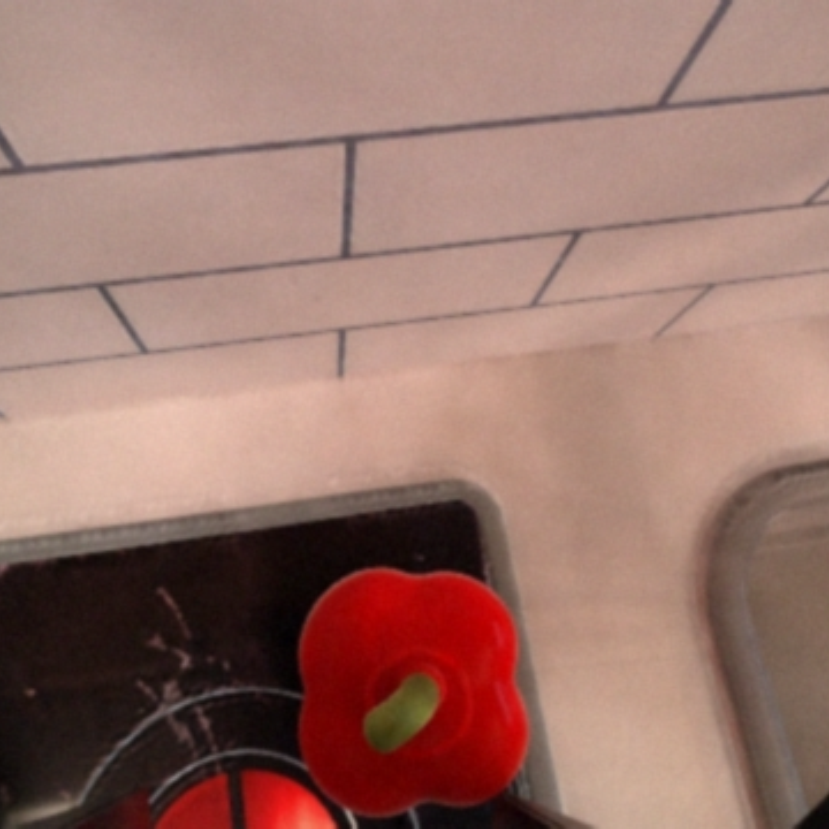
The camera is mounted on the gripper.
The camera sees the red pepper at a depth of 11.8 cm.
The real width of the red pepper is roughly 4.2 cm.
